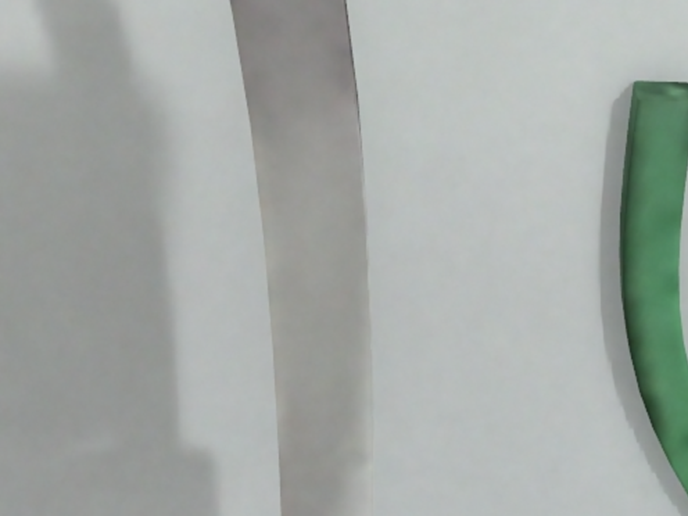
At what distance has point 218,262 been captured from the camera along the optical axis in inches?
5.54

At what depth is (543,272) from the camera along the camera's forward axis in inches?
5.39

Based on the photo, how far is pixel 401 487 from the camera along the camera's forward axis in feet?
0.50

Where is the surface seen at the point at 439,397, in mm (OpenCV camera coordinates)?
(11, 17, 146)

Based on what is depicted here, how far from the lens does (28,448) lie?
156 mm

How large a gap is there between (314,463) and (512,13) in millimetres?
64

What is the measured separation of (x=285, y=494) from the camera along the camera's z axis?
77 millimetres

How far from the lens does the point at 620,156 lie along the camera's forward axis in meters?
0.13

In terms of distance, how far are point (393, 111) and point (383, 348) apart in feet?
0.10

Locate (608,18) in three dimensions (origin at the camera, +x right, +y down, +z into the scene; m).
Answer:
(0.027, -0.024, 0.123)

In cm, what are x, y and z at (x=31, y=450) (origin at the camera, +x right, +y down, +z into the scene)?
(-4.0, 2.5, 15.6)

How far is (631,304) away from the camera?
0.13 meters

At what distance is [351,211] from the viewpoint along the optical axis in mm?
69

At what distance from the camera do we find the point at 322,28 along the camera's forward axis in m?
0.07
